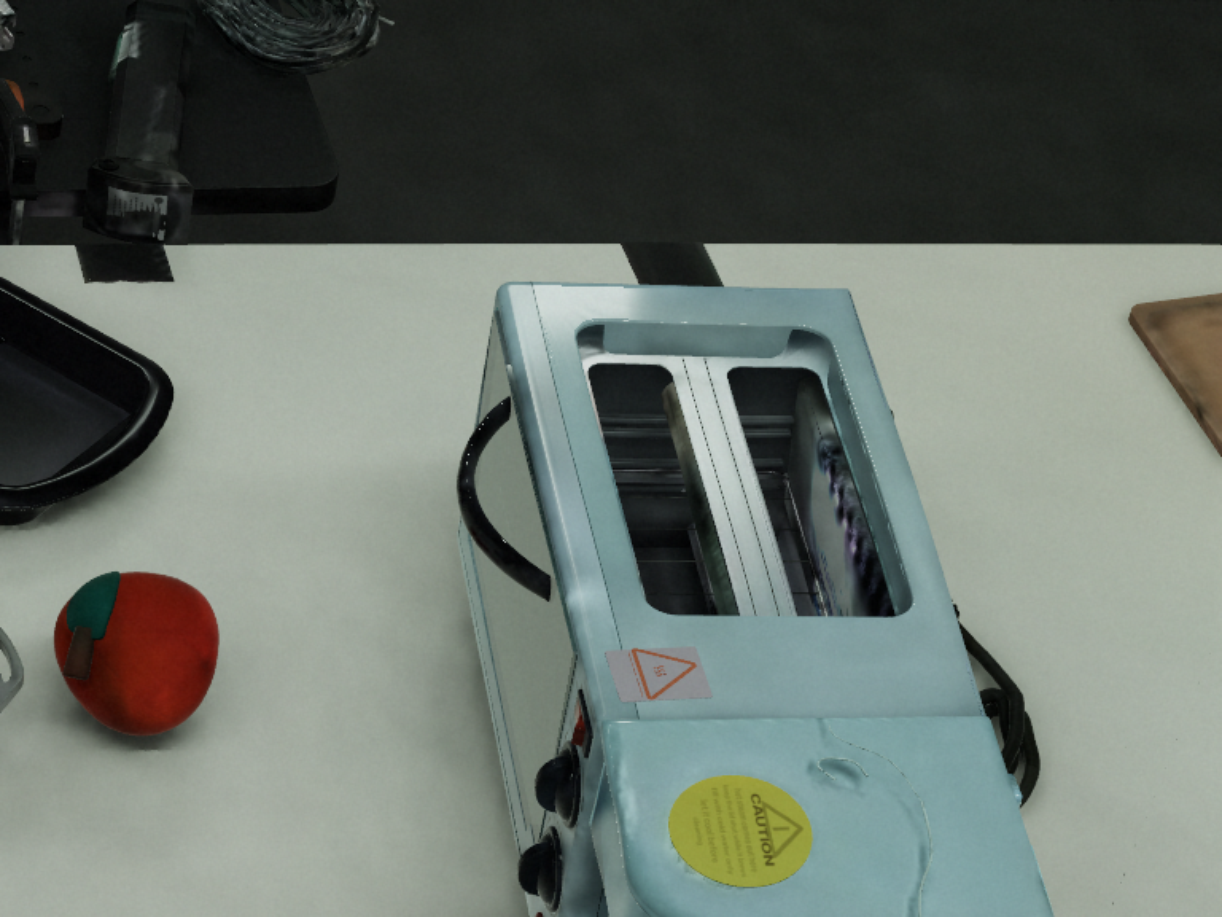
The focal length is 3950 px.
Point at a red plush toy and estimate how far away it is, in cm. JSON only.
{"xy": [156, 674], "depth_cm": 190.2}
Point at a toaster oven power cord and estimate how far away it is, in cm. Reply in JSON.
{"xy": [1017, 701], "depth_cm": 205.0}
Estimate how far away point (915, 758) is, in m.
1.724
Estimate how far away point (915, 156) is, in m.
3.809
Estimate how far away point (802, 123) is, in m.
3.817
